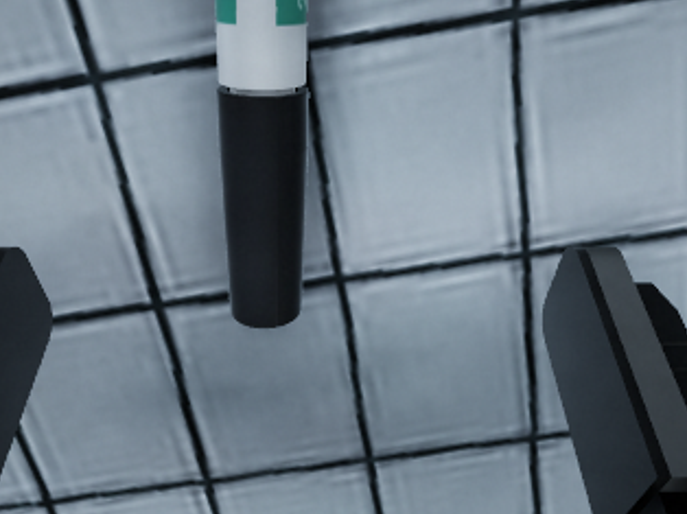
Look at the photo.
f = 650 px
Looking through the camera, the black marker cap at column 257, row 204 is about 4 in away.
